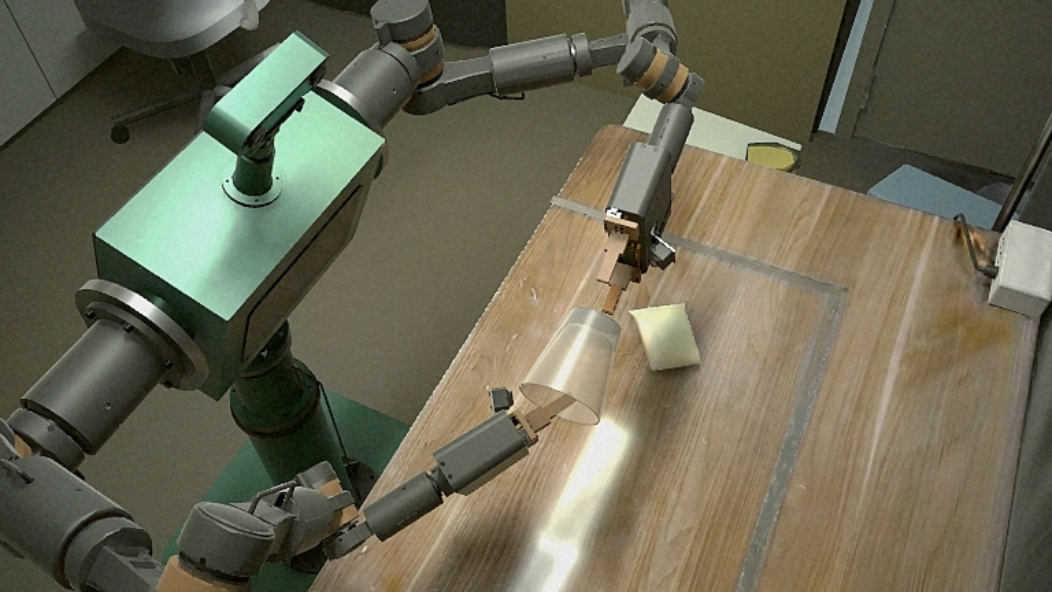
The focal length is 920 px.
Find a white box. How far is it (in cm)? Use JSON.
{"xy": [1012, 289], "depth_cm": 129.7}
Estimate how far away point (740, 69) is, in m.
2.761
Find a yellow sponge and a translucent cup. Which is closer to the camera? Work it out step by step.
Yellow sponge: pixel (674, 343), depth ≈ 128.5 cm
Translucent cup: pixel (584, 329), depth ≈ 98.1 cm
Depths: 98.1 < 128.5
Answer: translucent cup
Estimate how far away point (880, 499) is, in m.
1.150
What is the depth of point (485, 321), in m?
1.348
